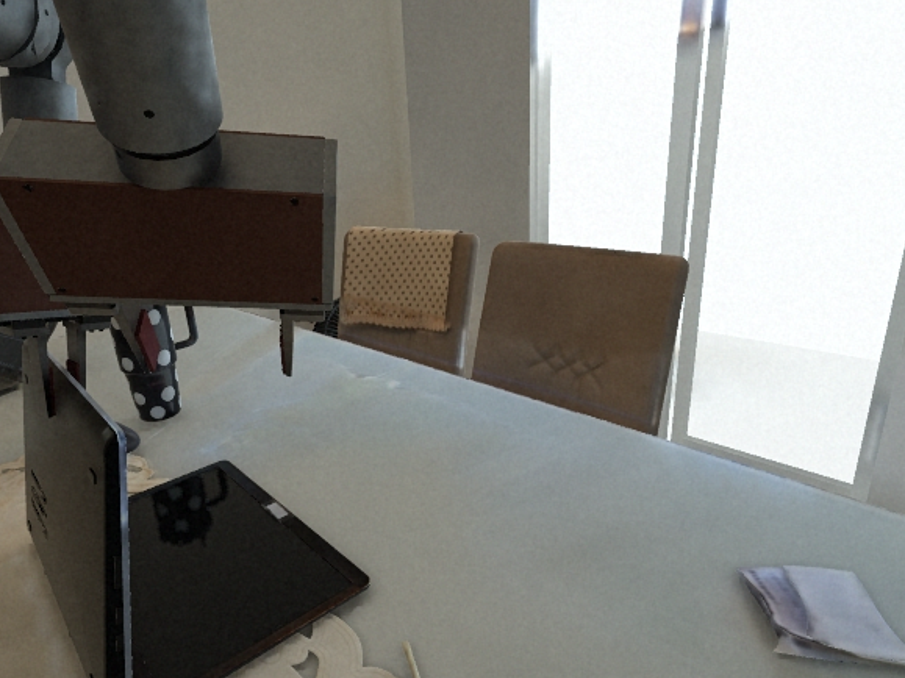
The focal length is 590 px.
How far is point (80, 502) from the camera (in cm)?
44.9
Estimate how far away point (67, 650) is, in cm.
52.6
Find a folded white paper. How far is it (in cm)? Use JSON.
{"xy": [802, 595], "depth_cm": 50.6}
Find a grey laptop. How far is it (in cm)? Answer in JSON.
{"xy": [205, 581], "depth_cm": 58.9}
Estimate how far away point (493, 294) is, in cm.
126.5
